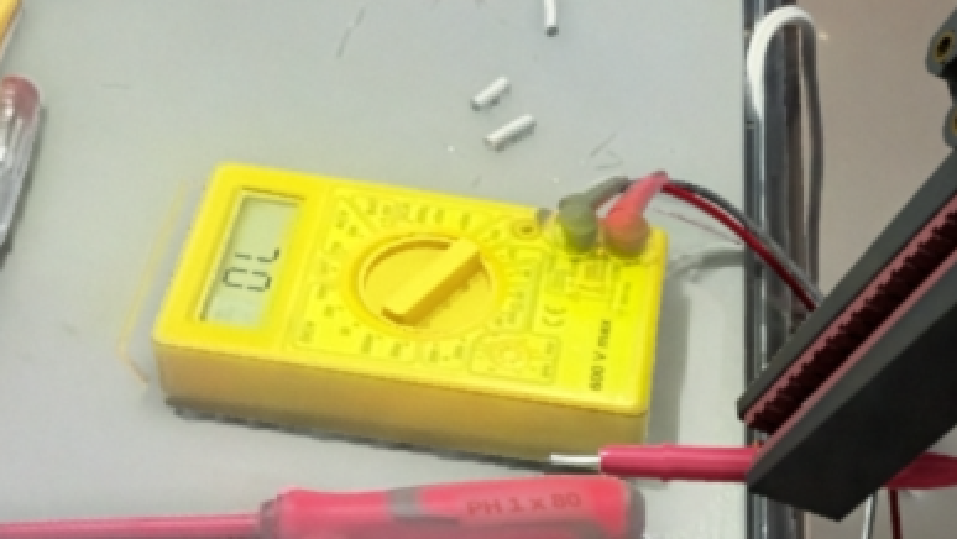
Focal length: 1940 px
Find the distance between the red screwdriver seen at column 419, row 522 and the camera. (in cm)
46.0 cm
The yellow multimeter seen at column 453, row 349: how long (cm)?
12.6 cm
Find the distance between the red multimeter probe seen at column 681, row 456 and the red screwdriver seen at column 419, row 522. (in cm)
9.9 cm
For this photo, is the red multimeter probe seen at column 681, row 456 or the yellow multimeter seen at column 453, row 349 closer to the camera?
the red multimeter probe
